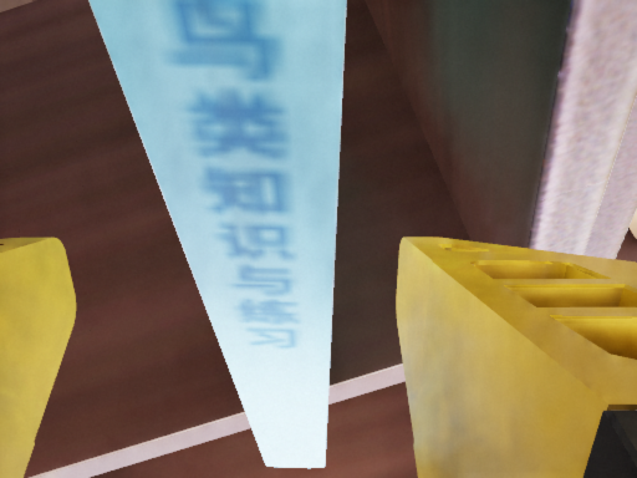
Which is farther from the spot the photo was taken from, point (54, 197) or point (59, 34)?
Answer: point (59, 34)
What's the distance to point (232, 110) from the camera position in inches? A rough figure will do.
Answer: 2 inches
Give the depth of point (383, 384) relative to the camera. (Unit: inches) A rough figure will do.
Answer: 9 inches
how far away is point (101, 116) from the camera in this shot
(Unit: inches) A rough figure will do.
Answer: 12 inches
